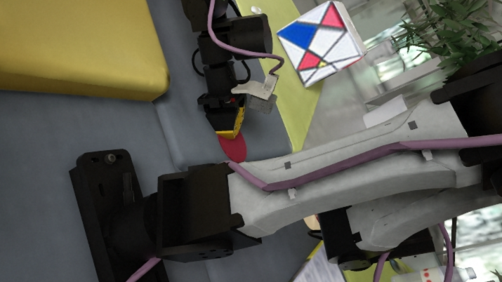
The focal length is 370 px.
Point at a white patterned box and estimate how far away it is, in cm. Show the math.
Location: (316, 49)
Edge pixels: (289, 59), (353, 25)
Apparent size = sqrt((353 - 289)^2 + (59 - 25)^2) = 72 px
True size: about 24.2 cm
Depth = focal length * true size / apparent size = 370 * 24.2 / 72 = 124.4 cm
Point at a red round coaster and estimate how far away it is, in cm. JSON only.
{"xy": [235, 151], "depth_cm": 71.8}
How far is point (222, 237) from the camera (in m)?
0.33
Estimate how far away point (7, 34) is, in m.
0.38
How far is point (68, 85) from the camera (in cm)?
44.6
